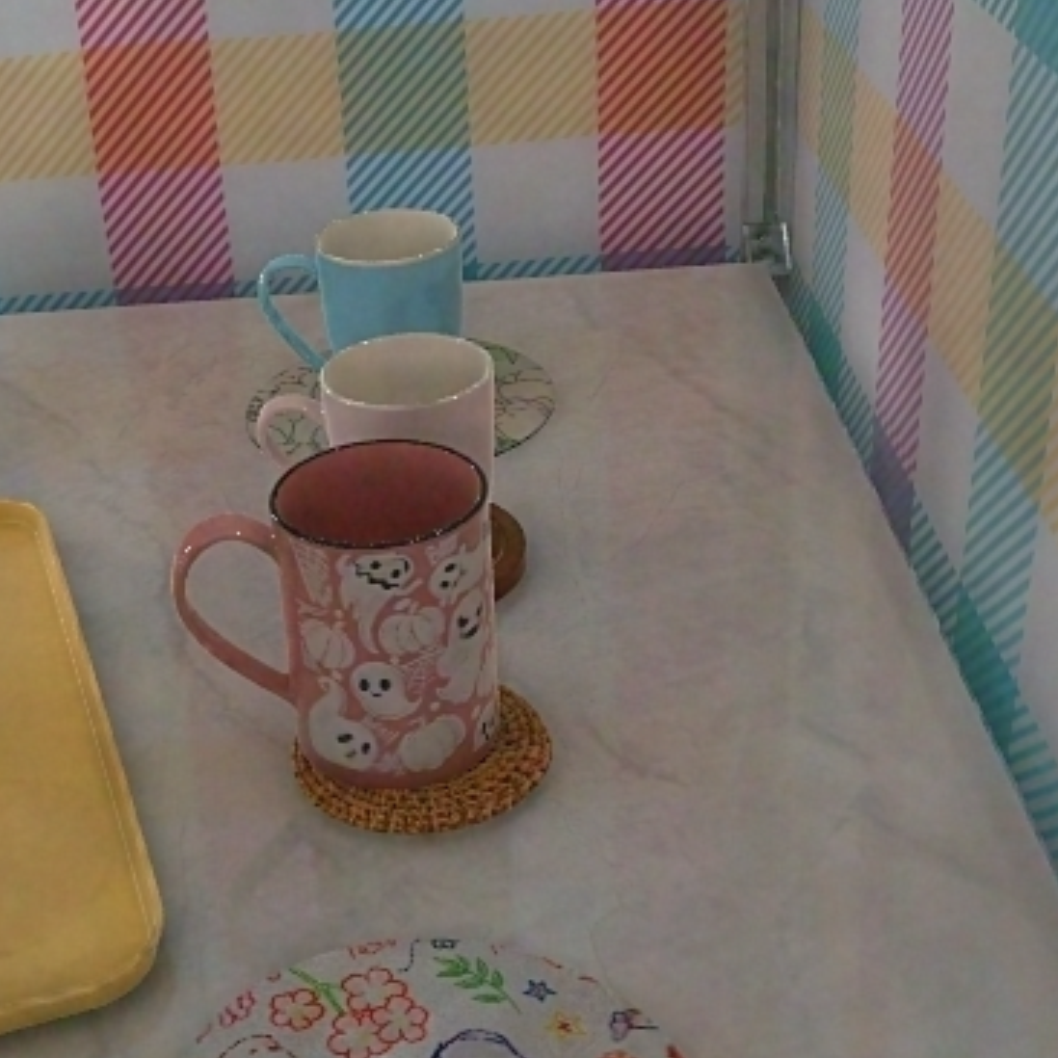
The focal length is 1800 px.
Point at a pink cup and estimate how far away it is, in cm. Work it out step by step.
Position in the image: (385, 695)
Edges: (325, 451), (342, 782)
Size in pixels = √((342 − 325)² + (782 − 451)²) = 331 px
True size ≈ 13.7 cm
Depth = focal length × true size / size in pixels = 1800 × 13.7 / 331 = 74.5 cm
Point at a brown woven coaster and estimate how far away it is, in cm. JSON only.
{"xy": [524, 767], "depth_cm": 73.9}
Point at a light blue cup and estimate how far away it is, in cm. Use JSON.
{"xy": [362, 293], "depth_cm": 99.0}
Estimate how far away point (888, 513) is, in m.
1.000
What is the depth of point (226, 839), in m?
0.730
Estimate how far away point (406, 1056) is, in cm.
61.7
